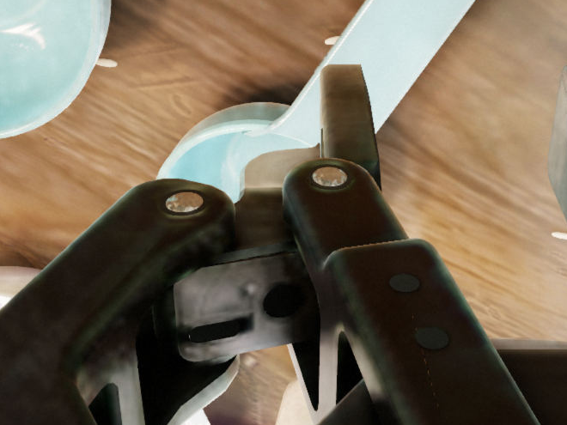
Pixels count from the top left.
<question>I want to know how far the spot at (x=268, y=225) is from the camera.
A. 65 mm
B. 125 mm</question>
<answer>B</answer>
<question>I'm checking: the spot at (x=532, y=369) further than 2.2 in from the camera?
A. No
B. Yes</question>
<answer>B</answer>
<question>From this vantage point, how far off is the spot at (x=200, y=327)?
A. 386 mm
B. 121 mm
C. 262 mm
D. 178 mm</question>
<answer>B</answer>
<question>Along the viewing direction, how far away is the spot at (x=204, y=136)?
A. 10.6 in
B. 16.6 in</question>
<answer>A</answer>
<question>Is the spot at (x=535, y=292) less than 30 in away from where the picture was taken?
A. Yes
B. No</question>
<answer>A</answer>
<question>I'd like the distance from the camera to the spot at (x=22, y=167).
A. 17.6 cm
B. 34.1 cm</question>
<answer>B</answer>
